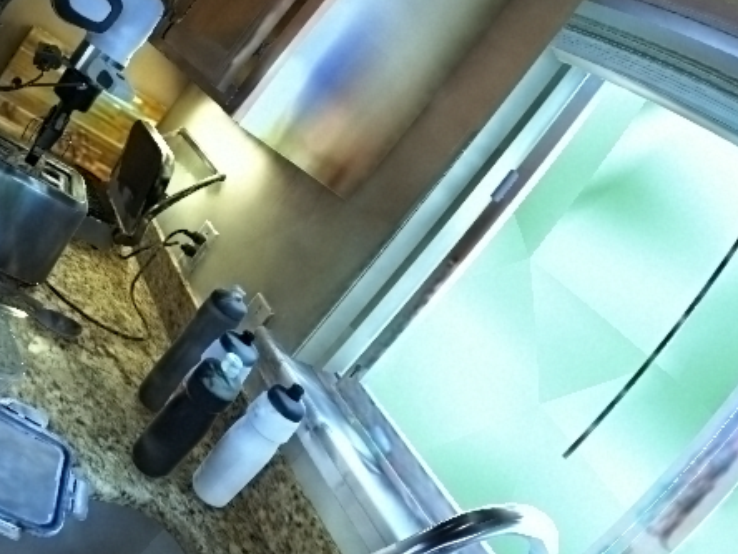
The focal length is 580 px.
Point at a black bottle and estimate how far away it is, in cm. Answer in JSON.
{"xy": [148, 455], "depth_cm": 78.9}
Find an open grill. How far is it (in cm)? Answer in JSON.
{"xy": [142, 162], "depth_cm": 137.4}
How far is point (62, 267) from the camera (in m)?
1.159
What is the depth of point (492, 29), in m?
0.946
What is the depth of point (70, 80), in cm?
85.2
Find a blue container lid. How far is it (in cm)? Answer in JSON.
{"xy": [0, 486], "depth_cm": 59.2}
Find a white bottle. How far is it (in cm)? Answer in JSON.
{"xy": [225, 483], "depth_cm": 82.4}
